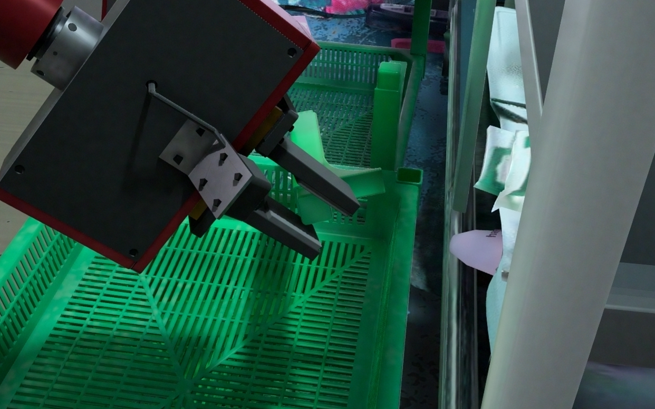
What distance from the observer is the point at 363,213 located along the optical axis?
2.150 ft

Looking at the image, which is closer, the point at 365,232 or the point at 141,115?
the point at 141,115

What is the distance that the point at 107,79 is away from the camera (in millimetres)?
348

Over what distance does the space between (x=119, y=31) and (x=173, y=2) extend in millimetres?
27

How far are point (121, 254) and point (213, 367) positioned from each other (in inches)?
6.99

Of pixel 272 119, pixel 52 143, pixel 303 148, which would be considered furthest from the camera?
pixel 303 148

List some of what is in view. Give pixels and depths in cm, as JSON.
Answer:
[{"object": "green tray", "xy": [414, 79], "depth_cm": 97.6}, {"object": "dark purple container", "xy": [402, 19], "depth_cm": 120.5}, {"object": "glass cabinet", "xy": [469, 91], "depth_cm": 59.4}]

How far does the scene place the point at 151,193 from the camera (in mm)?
377

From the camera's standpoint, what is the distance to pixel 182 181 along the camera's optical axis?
37.8 cm

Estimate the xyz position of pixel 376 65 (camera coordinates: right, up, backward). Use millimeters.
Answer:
(67, 190, -1052)

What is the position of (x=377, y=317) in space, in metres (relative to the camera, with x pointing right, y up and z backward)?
(0.038, -0.085, -0.580)

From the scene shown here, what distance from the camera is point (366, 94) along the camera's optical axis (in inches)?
41.82

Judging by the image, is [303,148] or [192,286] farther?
[192,286]

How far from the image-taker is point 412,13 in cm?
120.3

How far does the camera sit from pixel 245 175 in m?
0.350

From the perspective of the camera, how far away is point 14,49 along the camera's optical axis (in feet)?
1.101

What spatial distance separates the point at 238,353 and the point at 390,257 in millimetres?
141

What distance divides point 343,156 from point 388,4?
0.387m
